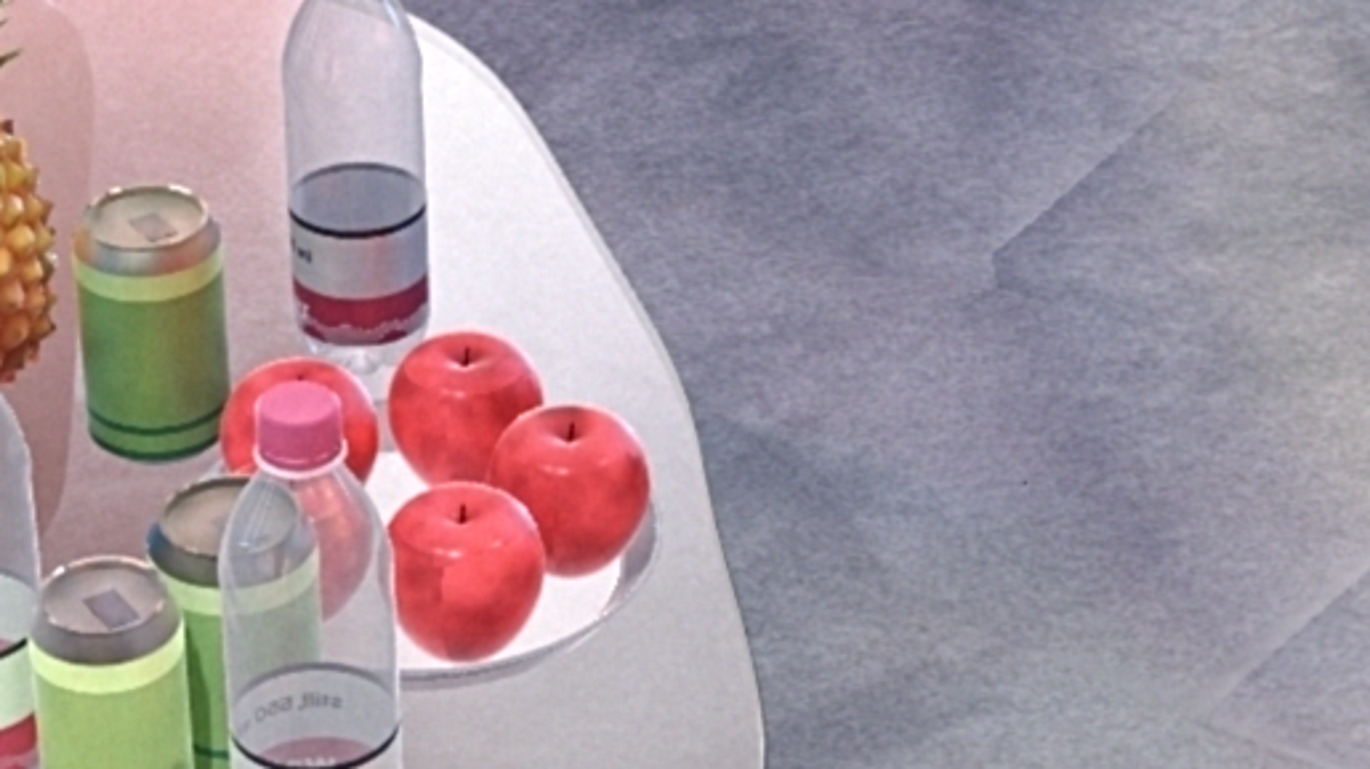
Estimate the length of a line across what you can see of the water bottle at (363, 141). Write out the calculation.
Physical size: about 6.3 cm
Opposite edges: (284, 145), (425, 139)
Size in the image = sqrt((425 - 284)^2 + (145 - 139)^2) = 141 px
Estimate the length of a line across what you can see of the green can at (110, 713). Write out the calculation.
Physical size: about 5.7 cm
Opposite edges: (37, 719), (188, 707)
Size in the image = sqrt((188 - 37)^2 + (719 - 707)^2) = 151 px
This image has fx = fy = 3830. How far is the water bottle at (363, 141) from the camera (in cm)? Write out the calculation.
Depth = focal length * physical size / size in the image = 3830 * 6.3 / 141 = 171.1 cm
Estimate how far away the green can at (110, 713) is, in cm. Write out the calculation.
Depth = focal length * physical size / size in the image = 3830 * 5.7 / 151 = 144.6 cm
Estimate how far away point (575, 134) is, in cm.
278.3
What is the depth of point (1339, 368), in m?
2.481
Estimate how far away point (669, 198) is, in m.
2.698
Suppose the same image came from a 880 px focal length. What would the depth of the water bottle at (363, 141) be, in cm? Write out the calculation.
Depth = focal length * physical size / size in the image = 880 * 6.3 / 141 = 39.3 cm
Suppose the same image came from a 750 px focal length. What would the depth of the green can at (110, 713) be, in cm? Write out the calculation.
Depth = focal length * physical size / size in the image = 750 * 5.7 / 151 = 28.3 cm
